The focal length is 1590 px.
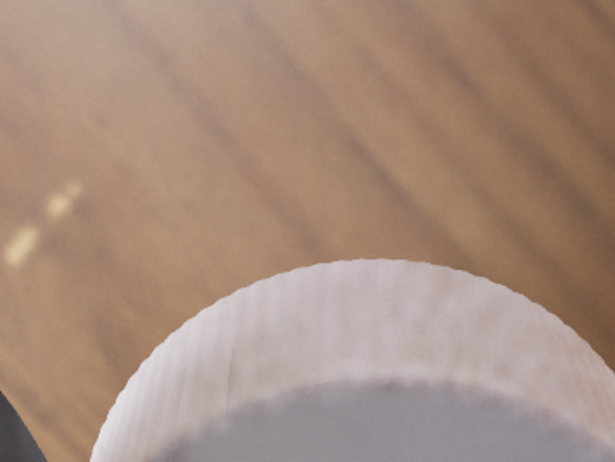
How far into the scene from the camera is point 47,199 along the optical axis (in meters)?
0.19

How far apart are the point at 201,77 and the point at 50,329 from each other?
0.04m

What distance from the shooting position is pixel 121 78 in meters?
0.18

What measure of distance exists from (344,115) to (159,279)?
3.0 centimetres

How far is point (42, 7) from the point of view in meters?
0.18

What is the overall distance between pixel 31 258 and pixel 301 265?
0.03 m

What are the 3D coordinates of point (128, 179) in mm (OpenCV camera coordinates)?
(-21, -6, 186)

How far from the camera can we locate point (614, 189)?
0.608ft

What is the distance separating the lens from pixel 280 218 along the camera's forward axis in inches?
7.38

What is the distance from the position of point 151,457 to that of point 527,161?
0.11 metres

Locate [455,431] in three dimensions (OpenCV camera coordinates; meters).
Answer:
(0.007, 0.010, 0.081)

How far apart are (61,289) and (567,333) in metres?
0.10

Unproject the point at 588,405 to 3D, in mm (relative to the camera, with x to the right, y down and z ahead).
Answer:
(15, 9, 85)

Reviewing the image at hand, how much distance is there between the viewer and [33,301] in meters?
0.19

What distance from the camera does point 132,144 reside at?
0.18m

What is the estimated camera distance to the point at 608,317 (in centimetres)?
19.1

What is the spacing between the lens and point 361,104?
183 mm
